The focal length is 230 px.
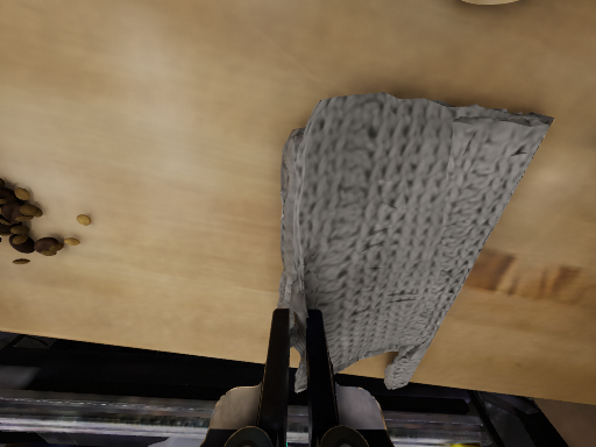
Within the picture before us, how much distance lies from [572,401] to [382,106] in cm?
31.7

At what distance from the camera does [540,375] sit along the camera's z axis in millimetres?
183

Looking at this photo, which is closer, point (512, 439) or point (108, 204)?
point (108, 204)

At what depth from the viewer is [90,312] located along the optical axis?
0.464 feet

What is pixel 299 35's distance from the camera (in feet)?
0.244

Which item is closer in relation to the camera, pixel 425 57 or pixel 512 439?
pixel 425 57

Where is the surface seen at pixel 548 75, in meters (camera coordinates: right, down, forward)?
(0.086, -0.051, 0.080)

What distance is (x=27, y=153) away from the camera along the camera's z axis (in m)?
0.093

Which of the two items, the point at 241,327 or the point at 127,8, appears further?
the point at 241,327

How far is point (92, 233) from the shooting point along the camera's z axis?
0.112 m

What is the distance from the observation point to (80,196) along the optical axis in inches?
4.02

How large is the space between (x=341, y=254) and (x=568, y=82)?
99mm

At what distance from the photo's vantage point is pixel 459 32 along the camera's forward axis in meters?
0.074

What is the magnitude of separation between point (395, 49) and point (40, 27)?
112mm

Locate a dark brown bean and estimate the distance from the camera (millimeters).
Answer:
(11,215), 101 millimeters

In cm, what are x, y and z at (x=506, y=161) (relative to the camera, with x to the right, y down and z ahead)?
(7.7, -2.3, 8.6)

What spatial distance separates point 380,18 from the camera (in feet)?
0.237
